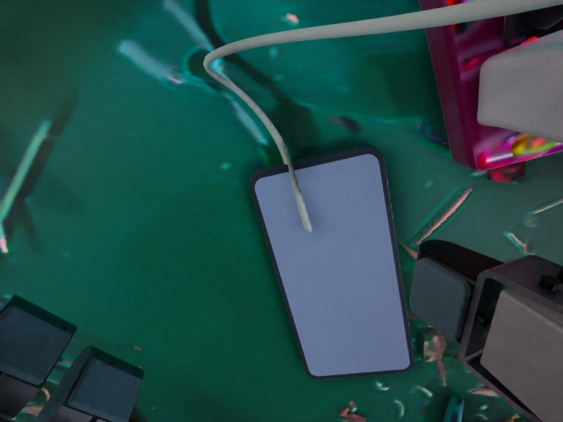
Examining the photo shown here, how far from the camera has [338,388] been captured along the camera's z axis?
0.746 ft

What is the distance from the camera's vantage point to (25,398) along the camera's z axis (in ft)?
0.316

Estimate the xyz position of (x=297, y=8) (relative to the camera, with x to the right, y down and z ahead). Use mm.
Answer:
(7, -96, 143)

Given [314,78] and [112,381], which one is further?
[314,78]

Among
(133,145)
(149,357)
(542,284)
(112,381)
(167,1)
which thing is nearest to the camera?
(542,284)

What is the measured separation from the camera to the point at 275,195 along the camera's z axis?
17.0cm

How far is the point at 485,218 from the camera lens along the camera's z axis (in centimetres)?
16.8

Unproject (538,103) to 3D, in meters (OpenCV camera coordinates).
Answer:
(0.071, -0.030, 0.083)

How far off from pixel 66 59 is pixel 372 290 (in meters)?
0.218

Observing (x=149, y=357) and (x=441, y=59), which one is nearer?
(x=441, y=59)

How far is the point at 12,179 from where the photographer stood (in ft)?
0.649

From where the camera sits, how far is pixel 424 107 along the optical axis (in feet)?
0.498

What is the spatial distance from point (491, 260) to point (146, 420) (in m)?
0.309

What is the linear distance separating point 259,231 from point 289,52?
0.101 metres

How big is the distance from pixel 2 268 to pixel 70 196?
9.4 cm

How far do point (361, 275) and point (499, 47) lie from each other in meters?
0.125

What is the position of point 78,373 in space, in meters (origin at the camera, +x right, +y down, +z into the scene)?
(-0.073, 0.059, 0.109)

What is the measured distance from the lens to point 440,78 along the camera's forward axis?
132 millimetres

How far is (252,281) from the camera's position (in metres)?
0.203

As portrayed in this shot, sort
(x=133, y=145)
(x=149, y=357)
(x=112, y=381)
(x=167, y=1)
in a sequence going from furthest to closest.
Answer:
(x=149, y=357)
(x=133, y=145)
(x=167, y=1)
(x=112, y=381)

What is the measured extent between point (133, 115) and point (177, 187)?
47mm

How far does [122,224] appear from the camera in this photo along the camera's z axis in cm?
19.9

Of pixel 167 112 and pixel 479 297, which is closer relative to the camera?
pixel 479 297
